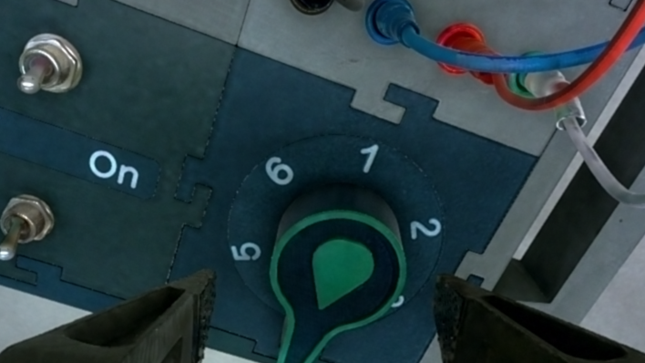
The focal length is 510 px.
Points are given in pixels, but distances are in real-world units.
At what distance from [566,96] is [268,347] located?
0.143m

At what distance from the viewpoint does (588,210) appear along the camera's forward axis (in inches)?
7.24

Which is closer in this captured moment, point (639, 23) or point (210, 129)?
point (639, 23)

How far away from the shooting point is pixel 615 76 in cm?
15.4

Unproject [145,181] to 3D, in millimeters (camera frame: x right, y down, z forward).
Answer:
(-58, 0, 164)

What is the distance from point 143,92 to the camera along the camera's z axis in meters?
0.154

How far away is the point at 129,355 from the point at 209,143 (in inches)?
3.41

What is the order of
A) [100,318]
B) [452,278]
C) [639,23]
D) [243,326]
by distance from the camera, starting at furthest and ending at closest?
1. [243,326]
2. [452,278]
3. [100,318]
4. [639,23]

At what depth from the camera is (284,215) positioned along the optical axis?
16.5 centimetres

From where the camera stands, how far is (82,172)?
163mm

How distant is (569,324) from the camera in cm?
10.5

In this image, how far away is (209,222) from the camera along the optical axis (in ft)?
0.560

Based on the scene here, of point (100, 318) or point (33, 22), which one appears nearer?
point (100, 318)

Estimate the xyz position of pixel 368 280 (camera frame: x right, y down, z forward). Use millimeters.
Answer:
(14, 31, 157)

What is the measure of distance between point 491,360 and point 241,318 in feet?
0.314

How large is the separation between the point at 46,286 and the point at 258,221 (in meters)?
0.084

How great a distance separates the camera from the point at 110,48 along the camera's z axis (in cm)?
14.9
